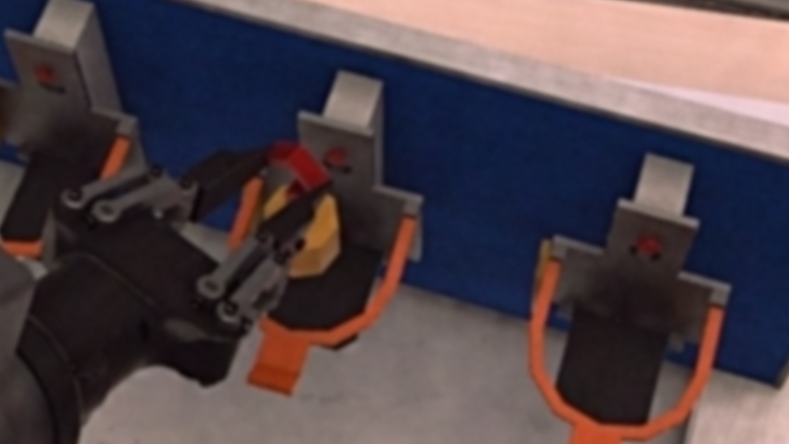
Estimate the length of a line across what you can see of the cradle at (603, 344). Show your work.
Actual span ≈ 8.4 cm
Opposite edges: (529, 326), (709, 370)
Apparent span = √((709 - 529)² + (370 - 326)²) = 185 px
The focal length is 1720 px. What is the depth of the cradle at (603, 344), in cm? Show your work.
Depth = focal length · actual span / apparent span = 1720 · 8.4 / 185 = 78.1 cm
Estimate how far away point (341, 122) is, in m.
0.79
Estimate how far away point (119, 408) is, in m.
1.01
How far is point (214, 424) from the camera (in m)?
1.00
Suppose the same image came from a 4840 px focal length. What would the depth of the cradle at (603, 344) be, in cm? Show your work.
Depth = focal length · actual span / apparent span = 4840 · 8.4 / 185 = 219.8 cm
